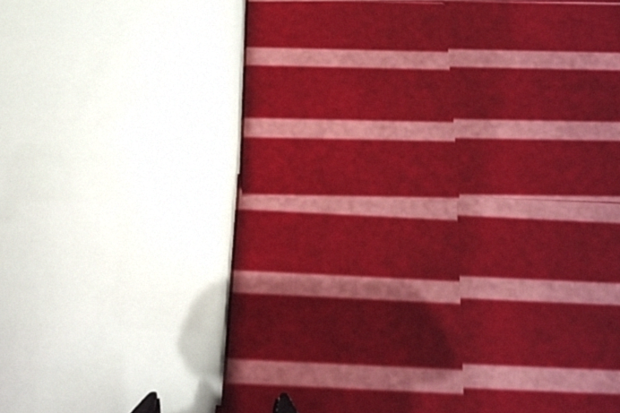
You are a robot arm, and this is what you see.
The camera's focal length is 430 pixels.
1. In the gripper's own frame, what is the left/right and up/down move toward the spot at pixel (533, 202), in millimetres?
99 right / 31 up
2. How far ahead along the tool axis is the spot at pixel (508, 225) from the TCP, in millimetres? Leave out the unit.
49
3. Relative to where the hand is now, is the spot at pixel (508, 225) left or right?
right
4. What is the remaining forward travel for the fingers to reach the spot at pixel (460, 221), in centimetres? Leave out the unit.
4.9
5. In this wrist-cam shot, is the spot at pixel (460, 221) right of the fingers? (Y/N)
Y
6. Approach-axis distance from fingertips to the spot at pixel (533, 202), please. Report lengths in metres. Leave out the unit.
0.052
